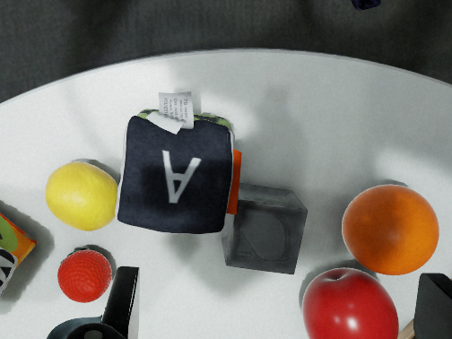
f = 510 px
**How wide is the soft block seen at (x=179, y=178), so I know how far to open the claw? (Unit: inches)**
3.2 inches.

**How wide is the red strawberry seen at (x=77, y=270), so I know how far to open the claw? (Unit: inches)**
1.7 inches.

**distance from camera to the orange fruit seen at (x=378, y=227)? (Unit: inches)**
14.9 inches.

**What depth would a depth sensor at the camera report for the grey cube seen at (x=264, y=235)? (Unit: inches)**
15.2 inches.

